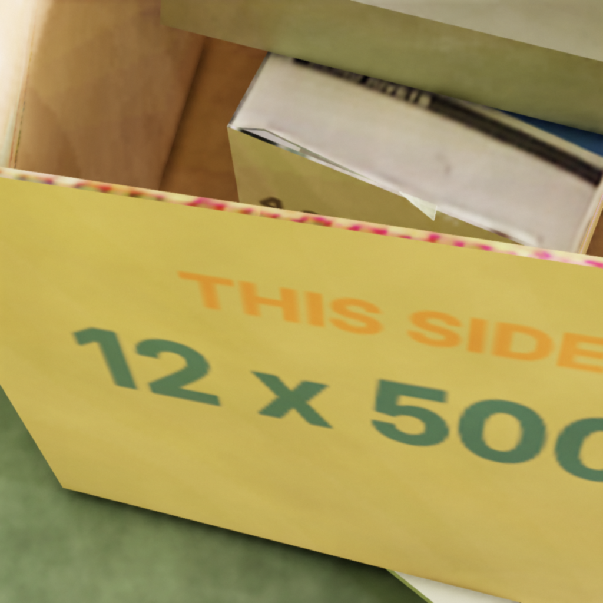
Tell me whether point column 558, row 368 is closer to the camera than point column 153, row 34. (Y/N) Y.
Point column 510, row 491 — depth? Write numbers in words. Four hundred fifty-four millimetres.
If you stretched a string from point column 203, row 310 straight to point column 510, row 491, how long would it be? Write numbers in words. One hundred eighteen millimetres.
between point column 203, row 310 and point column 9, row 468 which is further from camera Point column 9, row 468.
